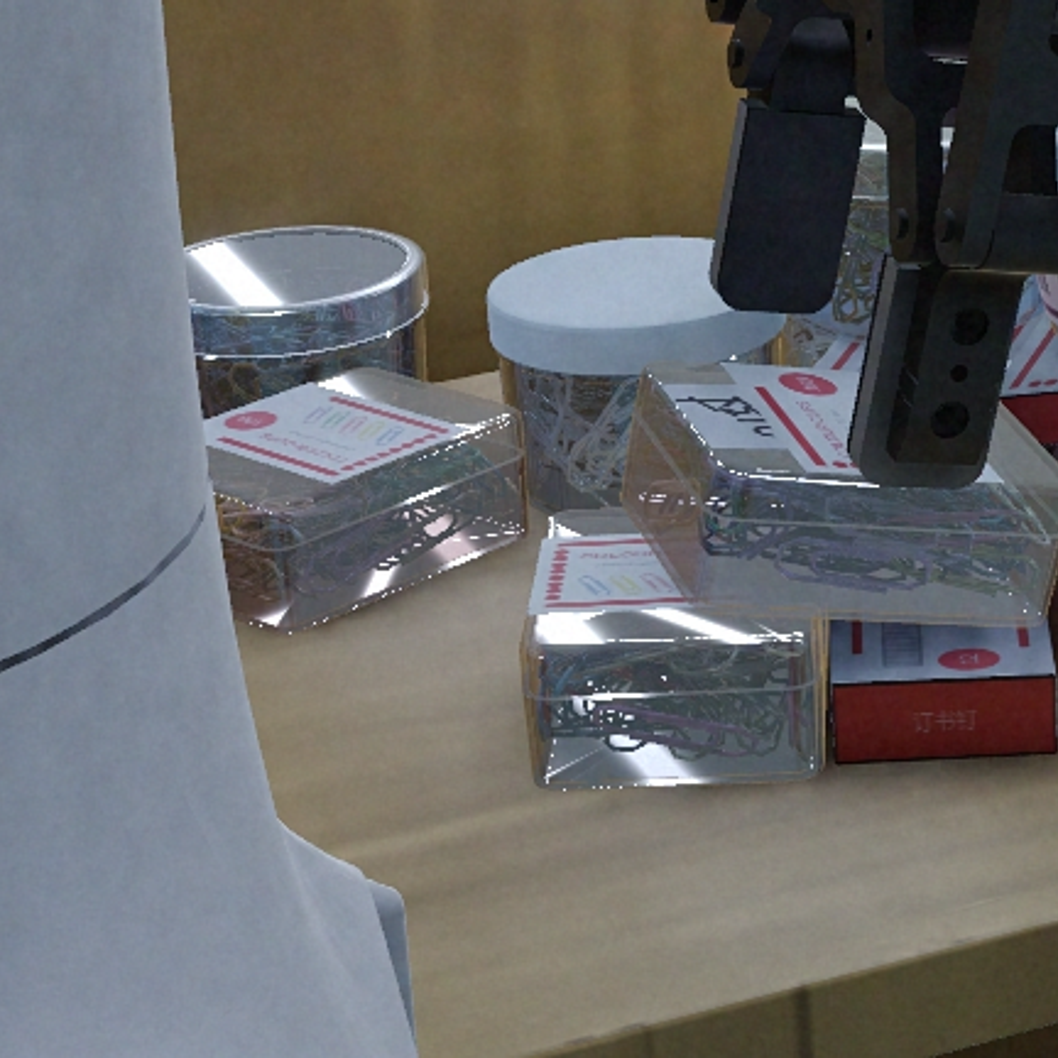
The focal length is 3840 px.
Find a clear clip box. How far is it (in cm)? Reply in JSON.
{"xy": [988, 581], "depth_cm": 65.5}
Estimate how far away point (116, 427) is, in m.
0.336
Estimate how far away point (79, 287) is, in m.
0.328
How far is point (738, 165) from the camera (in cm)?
67.8
